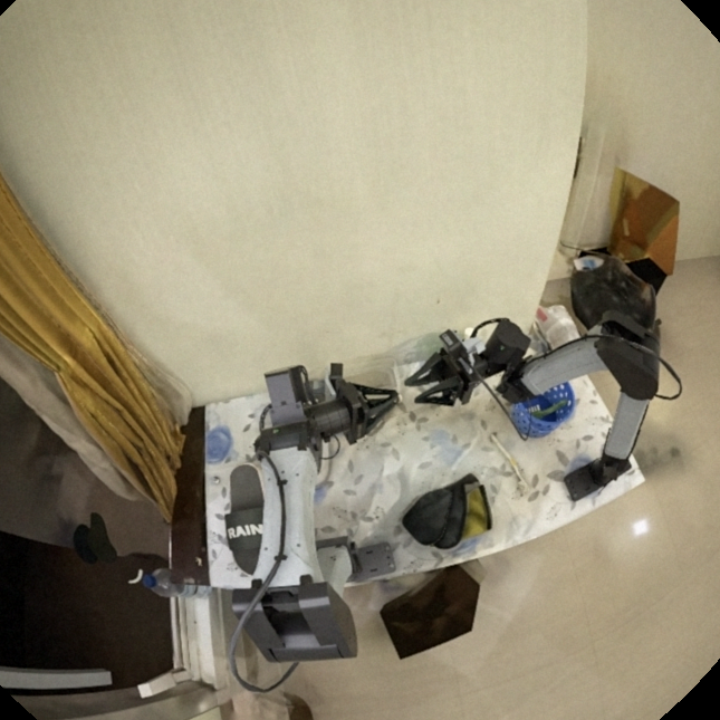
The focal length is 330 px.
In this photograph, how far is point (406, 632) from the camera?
2.596ft

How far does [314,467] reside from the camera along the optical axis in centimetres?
39.5

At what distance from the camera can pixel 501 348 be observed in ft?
1.77

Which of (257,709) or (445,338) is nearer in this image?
(445,338)

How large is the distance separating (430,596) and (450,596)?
0.212ft

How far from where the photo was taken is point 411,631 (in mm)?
792

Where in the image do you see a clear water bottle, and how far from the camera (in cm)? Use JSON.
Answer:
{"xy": [162, 582], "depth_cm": 57.9}

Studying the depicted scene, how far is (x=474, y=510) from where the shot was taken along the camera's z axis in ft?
2.10

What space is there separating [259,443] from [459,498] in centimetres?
45.4

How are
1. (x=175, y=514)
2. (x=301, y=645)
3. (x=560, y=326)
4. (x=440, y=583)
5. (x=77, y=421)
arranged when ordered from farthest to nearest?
(x=440, y=583)
(x=560, y=326)
(x=175, y=514)
(x=77, y=421)
(x=301, y=645)

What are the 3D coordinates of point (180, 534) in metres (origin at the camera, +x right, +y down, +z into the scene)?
(-0.447, 0.443, 0.673)

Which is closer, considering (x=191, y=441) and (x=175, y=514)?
(x=175, y=514)

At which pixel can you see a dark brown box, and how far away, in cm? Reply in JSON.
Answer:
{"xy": [404, 621], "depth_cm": 81.6}

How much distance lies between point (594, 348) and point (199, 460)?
919 mm

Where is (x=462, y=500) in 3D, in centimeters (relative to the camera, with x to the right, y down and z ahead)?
(22.1, 30.1, 64.8)

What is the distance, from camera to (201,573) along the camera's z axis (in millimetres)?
611

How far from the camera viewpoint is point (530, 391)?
562 millimetres

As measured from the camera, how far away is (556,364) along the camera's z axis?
48.9cm

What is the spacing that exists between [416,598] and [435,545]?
45.7 centimetres
